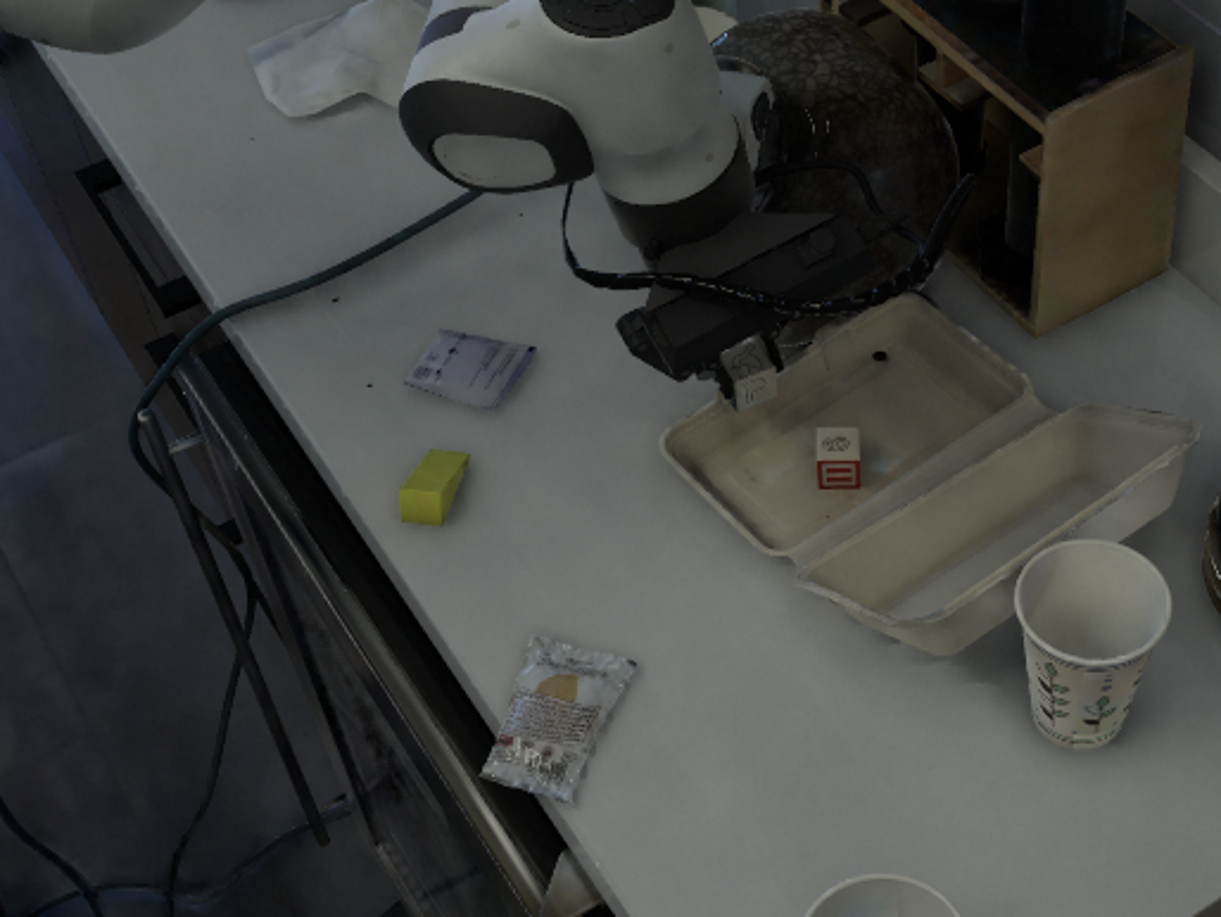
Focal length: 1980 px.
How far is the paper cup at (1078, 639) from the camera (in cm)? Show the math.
True span ≈ 8.3 cm
Opposite edges: (1017, 610), (1144, 670)
Apparent span = √((1144 − 1017)² + (670 − 610)²) = 140 px
Depth = focal length × true span / apparent span = 1980 × 8.3 / 140 = 117.4 cm
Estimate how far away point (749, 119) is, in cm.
116.8
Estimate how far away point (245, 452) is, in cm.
146.4
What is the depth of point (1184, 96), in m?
1.362
